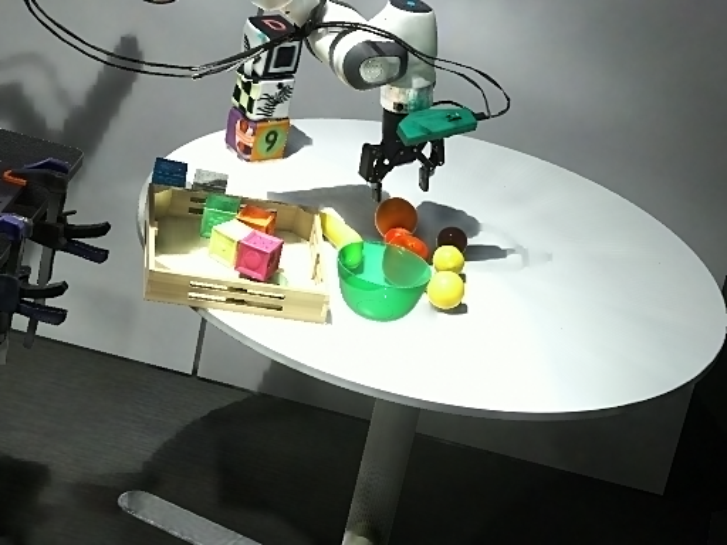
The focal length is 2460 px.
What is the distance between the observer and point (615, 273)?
410.6 cm

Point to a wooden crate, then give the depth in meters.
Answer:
[171,223], 3.937 meters

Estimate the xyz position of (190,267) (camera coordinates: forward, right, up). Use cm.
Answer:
(381.8, -26.8, 0.8)

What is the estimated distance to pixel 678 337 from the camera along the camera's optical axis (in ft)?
12.941

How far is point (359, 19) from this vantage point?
3.869 meters

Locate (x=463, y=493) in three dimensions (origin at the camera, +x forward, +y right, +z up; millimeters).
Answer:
(4769, 194, -429)

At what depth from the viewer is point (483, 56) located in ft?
14.938

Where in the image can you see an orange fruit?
(406, 212)

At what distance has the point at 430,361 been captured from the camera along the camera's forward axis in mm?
3714

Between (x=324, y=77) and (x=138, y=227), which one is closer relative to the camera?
(x=138, y=227)

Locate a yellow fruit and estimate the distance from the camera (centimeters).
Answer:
(446, 290), 383.9 centimeters

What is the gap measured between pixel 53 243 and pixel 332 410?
117.4 cm

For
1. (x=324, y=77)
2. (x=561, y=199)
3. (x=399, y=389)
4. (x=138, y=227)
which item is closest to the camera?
(x=399, y=389)

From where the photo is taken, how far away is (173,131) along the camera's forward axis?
4733mm

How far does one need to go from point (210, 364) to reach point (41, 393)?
0.353 metres

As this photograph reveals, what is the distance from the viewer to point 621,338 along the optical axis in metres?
3.901

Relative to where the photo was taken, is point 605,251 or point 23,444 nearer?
point 605,251

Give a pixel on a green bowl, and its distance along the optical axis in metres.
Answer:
(368, 273), 3.854 metres

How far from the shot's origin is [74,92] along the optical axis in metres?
4.736

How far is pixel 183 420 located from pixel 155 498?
301 millimetres

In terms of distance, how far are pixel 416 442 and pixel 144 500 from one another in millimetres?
638
